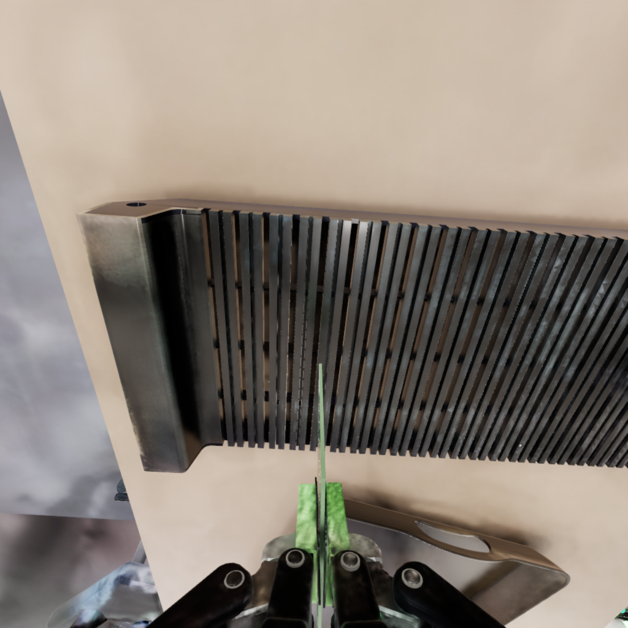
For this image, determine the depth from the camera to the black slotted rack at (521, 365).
That's 22.1 cm.
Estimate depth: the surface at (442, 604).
Roughly 9.4 cm from the viewpoint.
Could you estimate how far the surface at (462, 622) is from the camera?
The depth is 8.9 cm.
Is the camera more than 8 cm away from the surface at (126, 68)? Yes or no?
Yes.
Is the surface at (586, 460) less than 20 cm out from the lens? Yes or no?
No.
